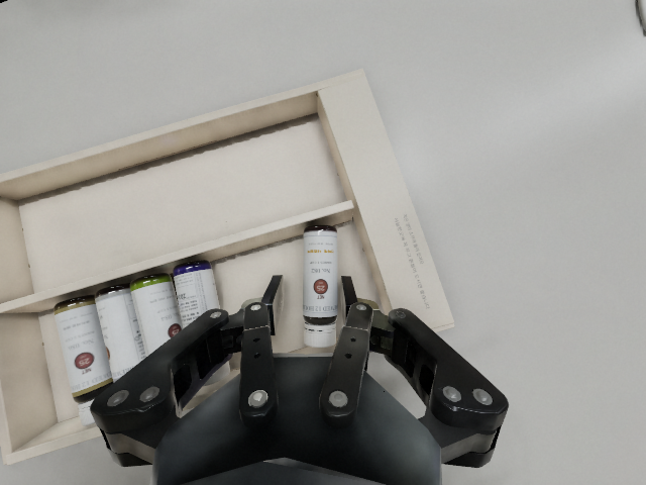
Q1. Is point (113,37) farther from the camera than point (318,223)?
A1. yes

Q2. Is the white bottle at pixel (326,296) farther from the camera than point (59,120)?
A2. no

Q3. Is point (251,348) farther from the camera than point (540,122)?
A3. no

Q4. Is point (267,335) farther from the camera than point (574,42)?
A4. no

